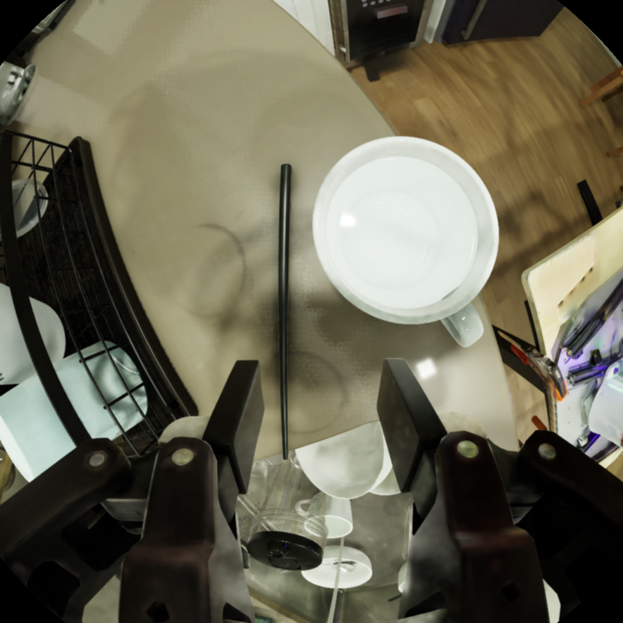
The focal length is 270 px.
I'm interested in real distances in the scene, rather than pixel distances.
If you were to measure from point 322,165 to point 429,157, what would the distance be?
88 millimetres

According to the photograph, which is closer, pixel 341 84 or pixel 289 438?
pixel 341 84

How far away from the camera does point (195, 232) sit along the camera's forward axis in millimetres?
201

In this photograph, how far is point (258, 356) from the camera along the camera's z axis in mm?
210

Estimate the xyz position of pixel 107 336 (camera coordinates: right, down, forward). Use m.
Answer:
(-0.211, 0.026, 0.228)

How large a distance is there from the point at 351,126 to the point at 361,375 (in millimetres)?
189

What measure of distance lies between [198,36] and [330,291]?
308 millimetres

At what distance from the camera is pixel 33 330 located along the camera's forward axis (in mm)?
116

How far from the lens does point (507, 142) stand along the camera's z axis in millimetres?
871

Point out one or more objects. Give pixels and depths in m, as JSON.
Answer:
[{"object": "black dish rack", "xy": [78, 228], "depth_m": 0.215}, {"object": "black utensil", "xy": [283, 211], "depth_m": 0.181}, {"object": "white mug", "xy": [413, 252], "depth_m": 0.130}]

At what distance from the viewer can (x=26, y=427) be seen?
0.312ft

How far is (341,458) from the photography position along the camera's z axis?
0.367 meters

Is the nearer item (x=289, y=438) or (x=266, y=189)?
(x=266, y=189)

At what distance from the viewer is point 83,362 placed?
0.151 metres

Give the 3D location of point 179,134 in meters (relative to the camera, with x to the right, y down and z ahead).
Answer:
(-0.117, -0.158, 0.188)

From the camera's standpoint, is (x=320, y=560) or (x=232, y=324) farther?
(x=320, y=560)

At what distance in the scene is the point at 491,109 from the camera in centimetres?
84.9

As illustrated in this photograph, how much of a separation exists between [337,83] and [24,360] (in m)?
0.322
